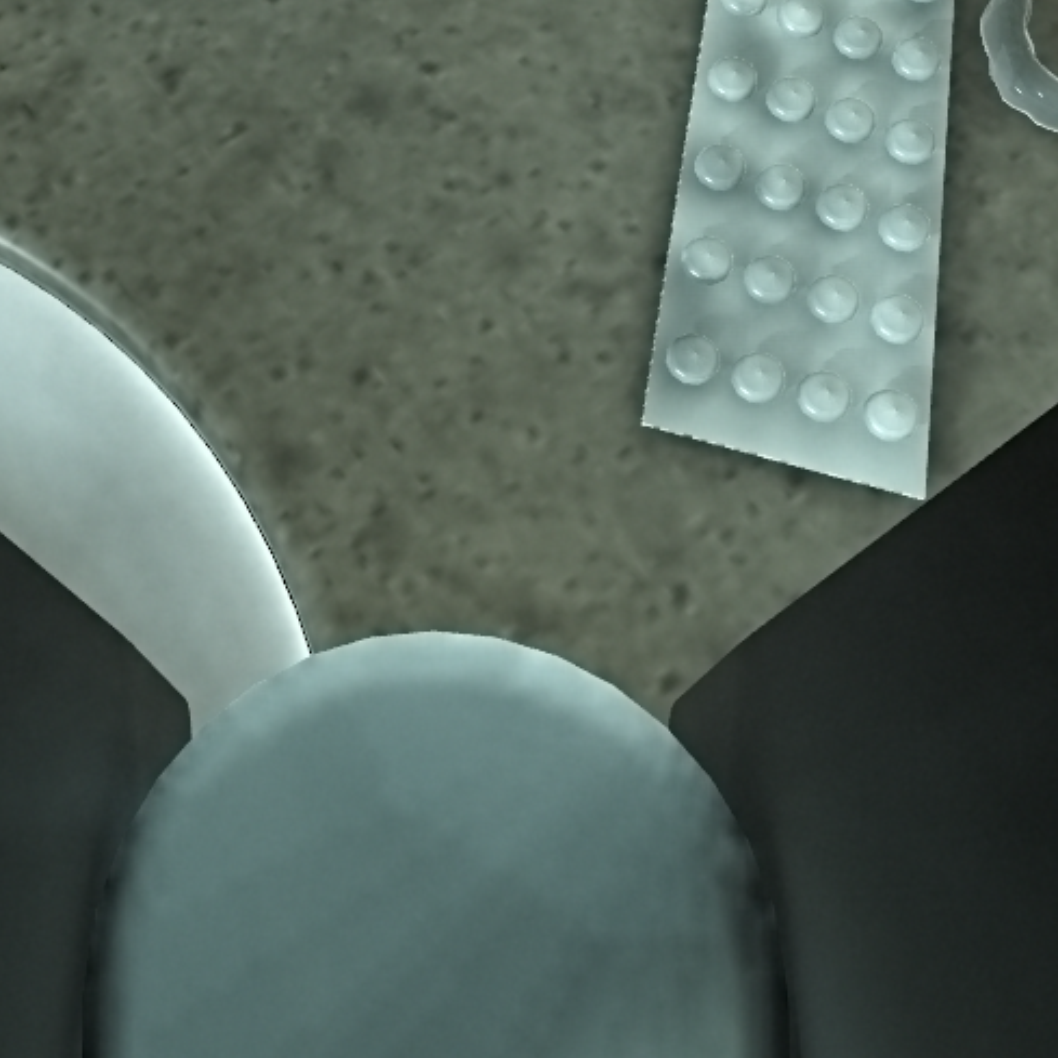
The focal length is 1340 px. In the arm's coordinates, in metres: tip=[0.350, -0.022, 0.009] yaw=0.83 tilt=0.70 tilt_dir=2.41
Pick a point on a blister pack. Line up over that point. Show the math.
Blister pack: at (812, 355)
Where the gripper would land: (412, 790)
Gap right in the image: about 0.073 m
Gap up in the image: about 0.085 m
Image right, in the arm's axes = (cos(yaw), sin(yaw)) = (cos(0.83), sin(0.83)) = (0.675, 0.738)
Image up, in the arm's axes = (-sin(yaw), cos(yaw)) = (-0.738, 0.675)
Move = gap right * image right + gap up * image up = 0.073 * (0.675, 0.738) + 0.085 * (-0.738, 0.675) = (-0.013, 0.111) m
Goal = tip + move = (0.350, -0.022) + (-0.013, 0.111) = (0.337, 0.089) m
Distance to move = sqrt((-0.013)^2 + 0.111^2) = 0.112 m
Lined up already (within 0.02 m)? 0.112 >= 0.02, so no
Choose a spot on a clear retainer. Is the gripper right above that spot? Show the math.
Clear retainer: at (1004, 31)
Where the gripper would land: (412, 790)
Gap right in the image: about 0.116 m
Gap up in the image: about 0.151 m
Image right, in the arm's axes = (cos(yaw), sin(yaw)) = (cos(0.83), sin(0.83)) = (0.675, 0.738)
Image up, in the arm's axes = (-sin(yaw), cos(yaw)) = (-0.738, 0.675)
Move = gap right * image right + gap up * image up = 0.116 * (0.675, 0.738) + 0.151 * (-0.738, 0.675) = (-0.033, 0.188) m
Goal = tip + move = (0.350, -0.022) + (-0.033, 0.188) = (0.317, 0.166) m
Distance to move = sqrt((-0.033)^2 + 0.188^2) = 0.191 m
Lined up (within 0.02 m)? 0.191 >= 0.02, so no
